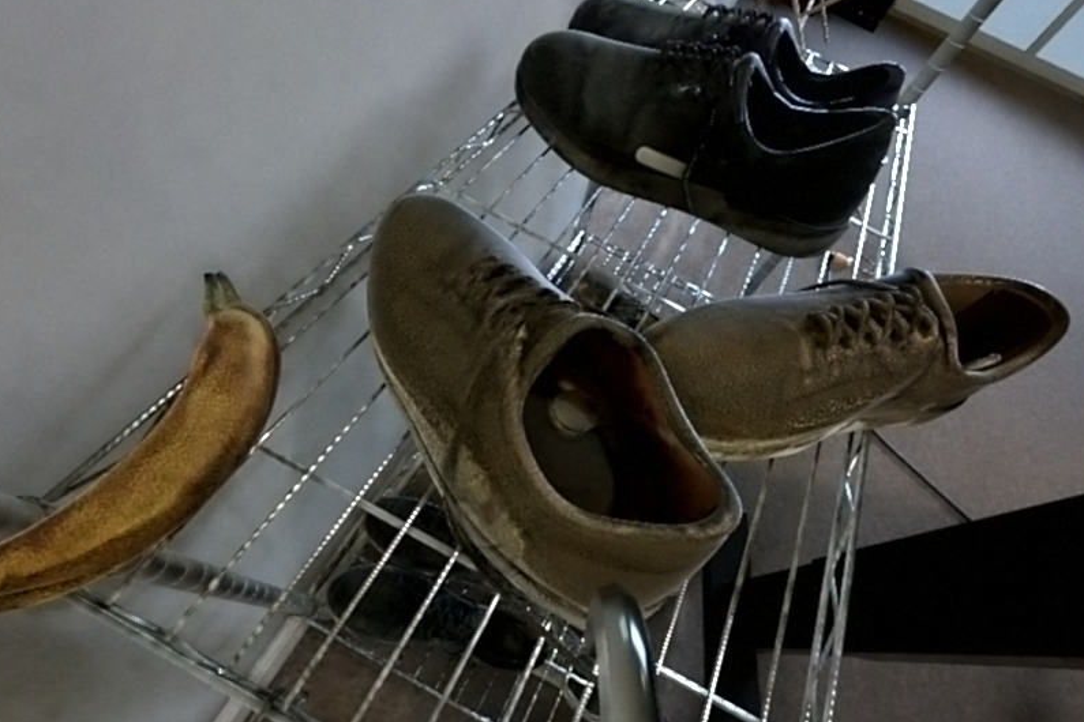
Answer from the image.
Can you estimate how wide the brown shoe located at column 495, row 363 actually is?
(A) 15.6 inches
(B) 8.5 inches
(C) 4.7 inches
(D) 2.5 inches
=> (C)
Camera distance of the yellow brown banana located at column 218, row 418?
(A) 3.1 inches
(B) 7.3 inches
(C) 4.8 inches
(D) 11.3 inches
=> (B)
What depth does the camera see the black shoe located at column 592, row 104 at?
(A) 13.8 inches
(B) 28.0 inches
=> (A)
How big is the black shoe located at column 592, row 104 along its longest side?
(A) 23.1 inches
(B) 6.0 inches
(C) 45.5 inches
(D) 11.7 inches
=> (D)
The brown shoe located at column 495, row 363 is how far from the camera?
(A) 7.6 inches
(B) 3.6 inches
(C) 0.8 inches
(D) 1.7 inches
=> (A)
